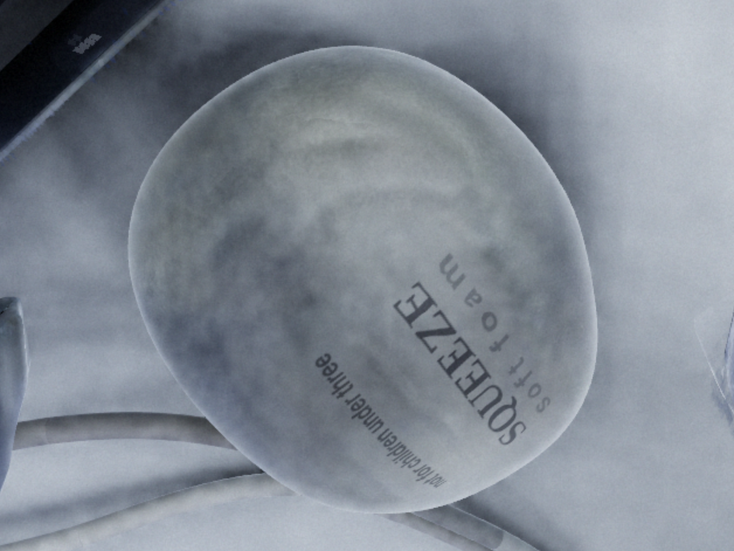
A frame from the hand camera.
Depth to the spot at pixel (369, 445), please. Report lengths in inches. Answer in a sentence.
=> The depth of the spot at pixel (369, 445) is 4.3 in.
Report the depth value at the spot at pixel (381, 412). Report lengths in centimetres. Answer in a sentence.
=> Looking through the camera, the spot at pixel (381, 412) is about 10.6 cm away.
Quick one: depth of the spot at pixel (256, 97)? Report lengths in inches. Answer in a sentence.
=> From the viewpoint of this photo, the spot at pixel (256, 97) is 4.1 in away.
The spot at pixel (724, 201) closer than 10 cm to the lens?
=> no
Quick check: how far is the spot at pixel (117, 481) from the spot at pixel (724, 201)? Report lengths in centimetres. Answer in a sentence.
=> Taking depth into account, the spot at pixel (117, 481) and the spot at pixel (724, 201) are 12.1 cm apart.
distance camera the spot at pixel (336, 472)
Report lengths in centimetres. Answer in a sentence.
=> The camera is separated from the spot at pixel (336, 472) by 11.2 cm.
